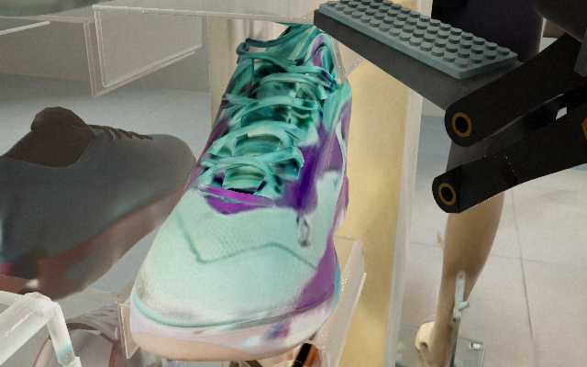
[request] Which is farther out, the spot at pixel [568, 134] or the spot at pixel [516, 279]?
[reply] It's the spot at pixel [516, 279].
[request] what's the real distance the spot at pixel [422, 19] to the spot at pixel [271, 43]
Measure in cm.
[reply] My estimate is 22 centimeters.
[request] am i right that the spot at pixel [271, 43] is further from camera than the spot at pixel [581, 8]
Write 1 for yes and 0 for no.
[reply] 1
[request] What's the as-the-crow-flies distance from the spot at pixel [238, 76] to the spot at pixel [581, 8]? Measure in cm.
[reply] ~31 centimeters
[request] From the camera, how far is the spot at pixel [554, 244]? Measure in cm.
[reply] Maybe 192 centimeters.
[request] Estimate the distance between the camera and the spot at pixel [422, 19]. Measure in cm.
[reply] That's 17 centimeters.
[request] Looking at this photo, what's the depth of the spot at pixel [238, 76]? Measure in cm.
[reply] The camera is 38 centimeters from the spot at pixel [238, 76].
